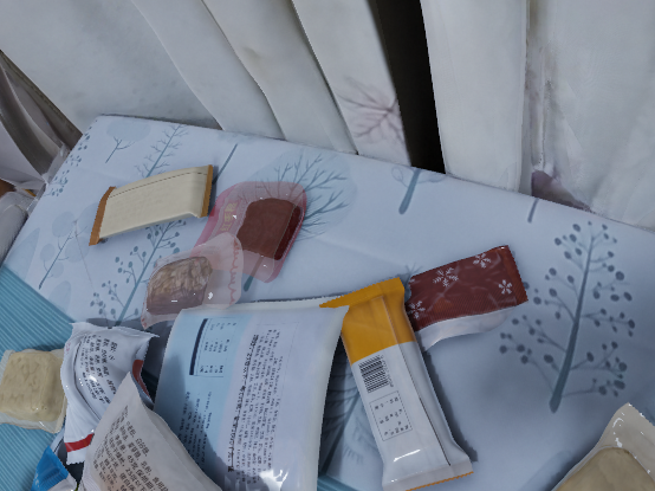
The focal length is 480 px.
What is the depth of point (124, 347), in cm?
30.8
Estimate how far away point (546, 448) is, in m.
0.262
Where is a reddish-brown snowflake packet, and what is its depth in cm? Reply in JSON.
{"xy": [459, 310], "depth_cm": 30.1}
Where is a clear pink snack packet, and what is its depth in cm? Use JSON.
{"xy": [261, 223], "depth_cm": 34.8}
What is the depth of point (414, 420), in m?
0.265
